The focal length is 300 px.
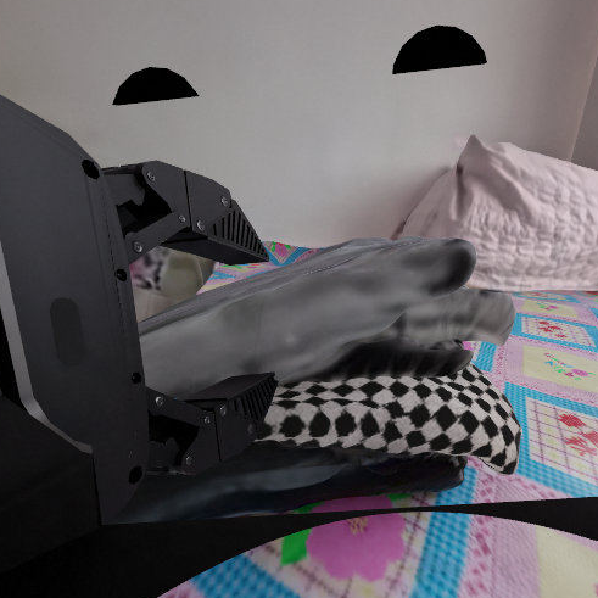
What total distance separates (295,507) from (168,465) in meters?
0.188

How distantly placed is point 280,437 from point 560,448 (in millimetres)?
340

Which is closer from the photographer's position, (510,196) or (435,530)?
(435,530)

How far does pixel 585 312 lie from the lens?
0.749 meters

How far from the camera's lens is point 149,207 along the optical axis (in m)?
0.129

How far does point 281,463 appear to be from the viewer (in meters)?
0.236

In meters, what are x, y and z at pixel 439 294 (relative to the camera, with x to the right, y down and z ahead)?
(0.087, -0.002, 0.164)

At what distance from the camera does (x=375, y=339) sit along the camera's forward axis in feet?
0.671

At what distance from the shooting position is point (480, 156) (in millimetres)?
1024

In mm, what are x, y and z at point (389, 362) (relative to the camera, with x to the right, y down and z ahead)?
(74, 50, 213)

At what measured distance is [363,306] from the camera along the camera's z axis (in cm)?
17.2

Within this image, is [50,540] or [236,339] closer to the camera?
[50,540]

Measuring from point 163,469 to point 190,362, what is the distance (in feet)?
0.264

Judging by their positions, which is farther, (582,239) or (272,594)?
(582,239)

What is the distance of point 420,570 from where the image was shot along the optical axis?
0.598 feet

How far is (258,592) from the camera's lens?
0.630 feet

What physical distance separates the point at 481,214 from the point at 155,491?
119.3cm
